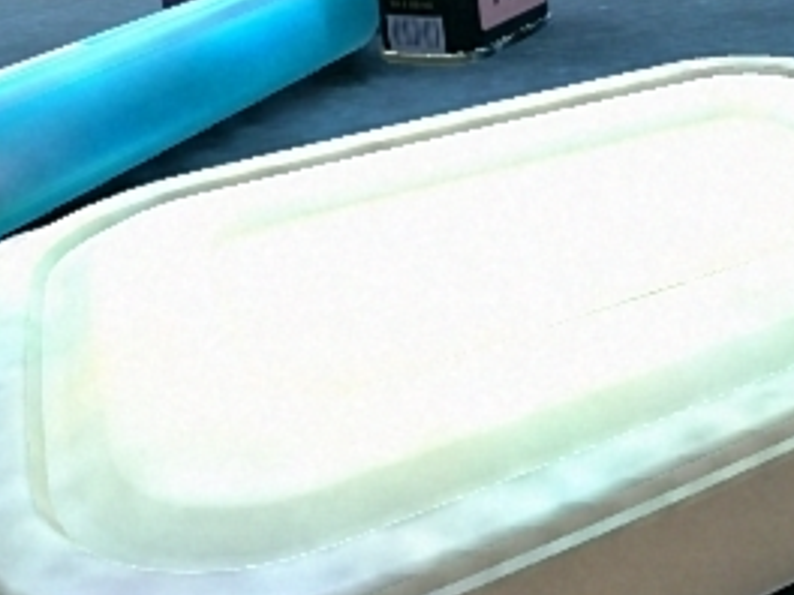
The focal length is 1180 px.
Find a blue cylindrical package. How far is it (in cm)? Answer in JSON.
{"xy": [16, 157], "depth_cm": 33.0}
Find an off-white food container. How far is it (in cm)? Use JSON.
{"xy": [446, 428], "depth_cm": 14.0}
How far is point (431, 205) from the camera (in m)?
0.213
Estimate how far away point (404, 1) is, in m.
0.501
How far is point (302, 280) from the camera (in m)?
0.186
